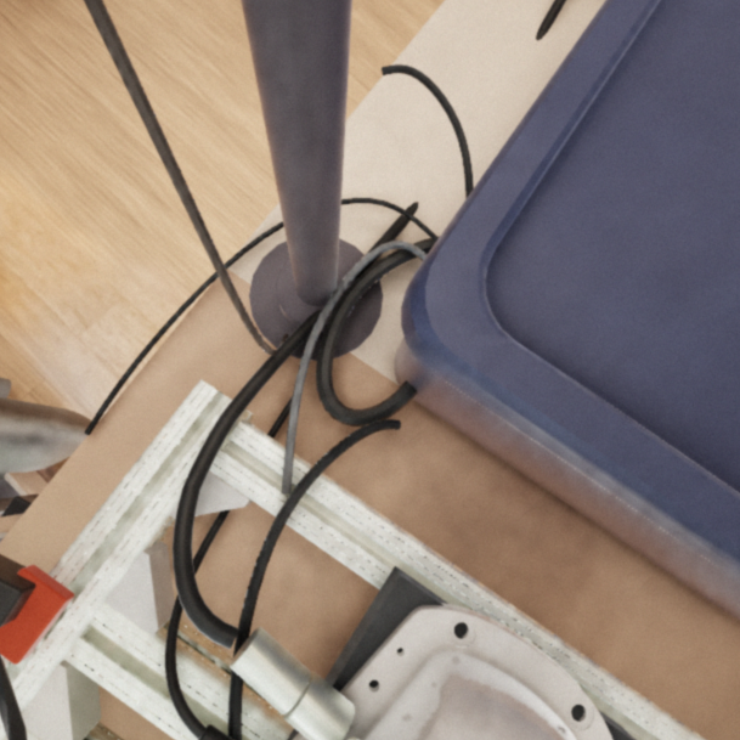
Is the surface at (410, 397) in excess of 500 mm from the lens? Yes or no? no
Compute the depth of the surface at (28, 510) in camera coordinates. 313 mm
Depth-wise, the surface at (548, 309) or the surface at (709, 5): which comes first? the surface at (548, 309)
